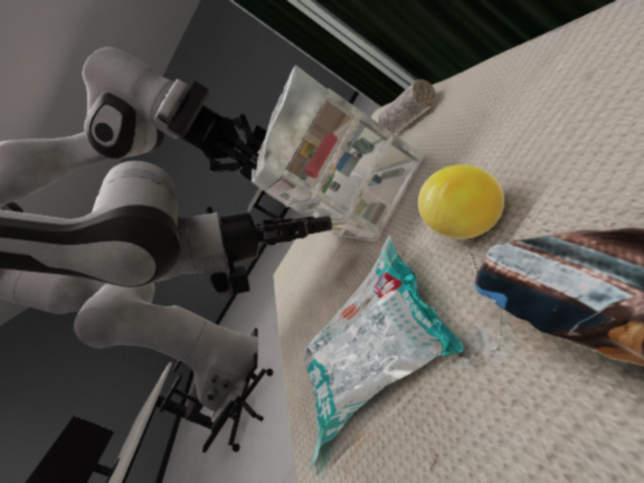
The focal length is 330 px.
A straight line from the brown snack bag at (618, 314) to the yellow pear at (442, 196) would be 169 millimeters long.
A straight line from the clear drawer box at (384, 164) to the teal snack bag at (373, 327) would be 283 millimeters long.
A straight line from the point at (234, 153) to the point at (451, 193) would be 415 millimeters long.
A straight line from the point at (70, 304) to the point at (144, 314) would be 176 millimeters long.
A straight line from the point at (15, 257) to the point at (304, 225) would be 326 millimeters long.
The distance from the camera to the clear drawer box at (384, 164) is 536 millimeters.
